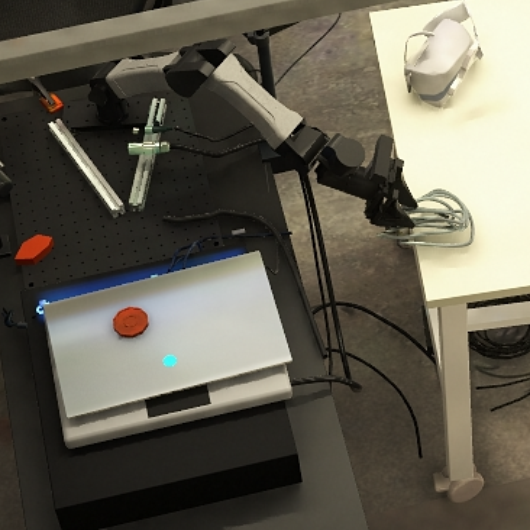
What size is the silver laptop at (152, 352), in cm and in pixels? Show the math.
True size: about 40.5 cm
Edges: (53, 375), (280, 323)
Size in pixels = sqrt((280 - 53)^2 + (375 - 323)^2) = 233 px
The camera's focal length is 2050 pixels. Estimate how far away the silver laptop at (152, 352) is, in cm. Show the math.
Depth = focal length * true size / size in pixels = 2050 * 40.5 / 233 = 356.3 cm
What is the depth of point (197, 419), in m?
3.534
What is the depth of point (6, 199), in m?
4.003
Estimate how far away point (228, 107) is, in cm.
411.4
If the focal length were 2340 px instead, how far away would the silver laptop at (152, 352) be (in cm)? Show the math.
Depth = focal length * true size / size in pixels = 2340 * 40.5 / 233 = 406.7 cm
